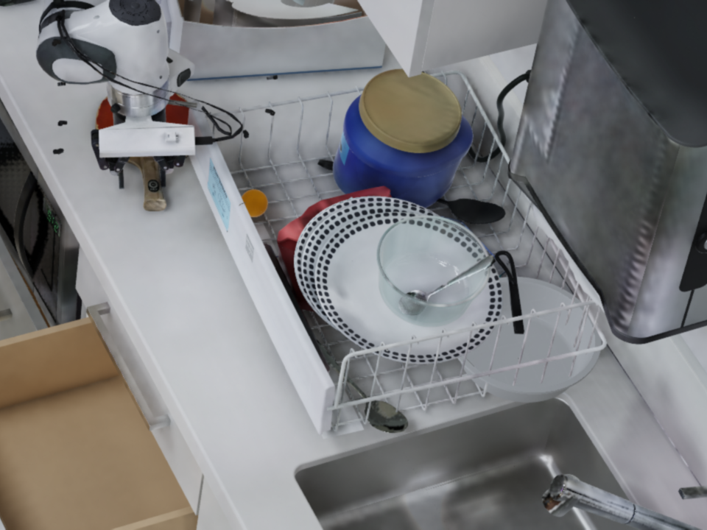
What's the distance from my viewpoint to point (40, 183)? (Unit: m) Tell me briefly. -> About 4.52 m.
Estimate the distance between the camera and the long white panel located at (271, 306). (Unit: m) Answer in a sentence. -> The depth is 4.12 m.
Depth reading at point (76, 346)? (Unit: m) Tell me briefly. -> About 4.51 m.
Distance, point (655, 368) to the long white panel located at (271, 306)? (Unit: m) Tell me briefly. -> 0.54 m
